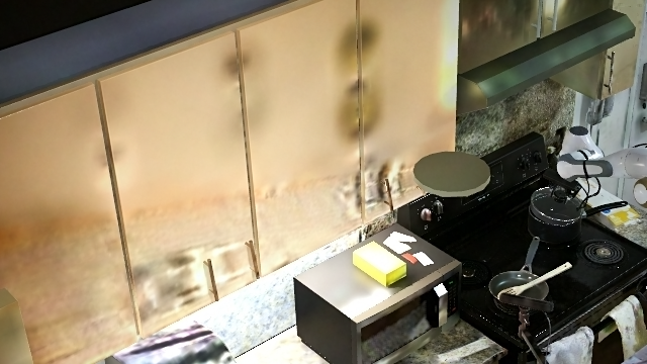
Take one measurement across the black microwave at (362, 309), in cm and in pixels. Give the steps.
Real span ≈ 61.8 cm
Opposite edges: (302, 342), (457, 260)
Span in the image = √((457 - 302)² + (342 - 260)²) = 175 px
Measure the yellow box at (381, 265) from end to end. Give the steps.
Real span ≈ 18.2 cm
Opposite edges: (358, 249), (401, 278)
Span in the image = √((401 - 358)² + (278 - 249)²) = 52 px
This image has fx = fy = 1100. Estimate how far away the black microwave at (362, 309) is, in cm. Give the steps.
Distance = focal length × real span / span in the image = 1100 × 61.8 / 175 = 388.5 cm
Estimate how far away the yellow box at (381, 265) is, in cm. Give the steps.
Distance = focal length × real span / span in the image = 1100 × 18.2 / 52 = 385.0 cm
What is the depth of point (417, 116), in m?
3.475
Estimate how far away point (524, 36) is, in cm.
366.8
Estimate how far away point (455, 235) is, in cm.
429.0
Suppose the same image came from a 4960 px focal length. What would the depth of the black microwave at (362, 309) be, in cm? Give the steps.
Distance = focal length × real span / span in the image = 4960 × 61.8 / 175 = 1751.6 cm
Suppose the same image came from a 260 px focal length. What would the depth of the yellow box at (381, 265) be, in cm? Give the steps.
Distance = focal length × real span / span in the image = 260 × 18.2 / 52 = 91.0 cm
